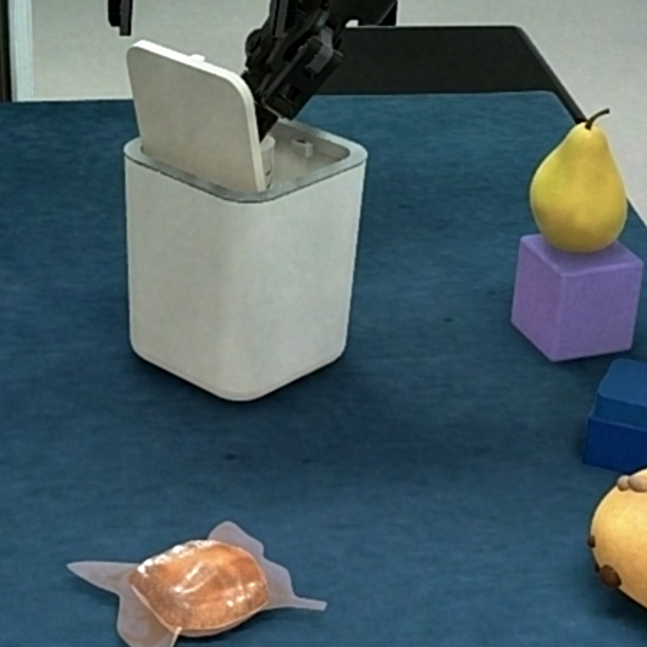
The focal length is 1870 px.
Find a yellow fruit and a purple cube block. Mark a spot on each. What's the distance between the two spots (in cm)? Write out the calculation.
Yellow fruit: pixel (585, 173), depth ~ 135.7 cm
Purple cube block: pixel (561, 303), depth ~ 139.6 cm
Difference in the image plane ~ 9.1 cm
Depth difference = 139.6 - 135.7 = 3.9 cm
Total distance = sqrt(difference in the image plane**2 + depth difference**2) = sqrt(9.1**2 + 3.9**2) = 9.9 cm
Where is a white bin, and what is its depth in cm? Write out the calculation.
Location: (203, 309)
Opposite edges: (126, 218), (358, 225)
Size in the image = sqrt((358 - 126)**2 + (225 - 218)**2) = 232 px
Actual size ~ 16.7 cm
Depth = focal length * actual size / size in the image = 1870 * 16.7 / 232 = 134.6 cm
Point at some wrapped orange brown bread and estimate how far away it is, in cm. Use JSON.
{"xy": [188, 597], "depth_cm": 111.2}
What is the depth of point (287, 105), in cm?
127.4
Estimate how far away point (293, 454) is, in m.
1.300
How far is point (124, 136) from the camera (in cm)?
179.5
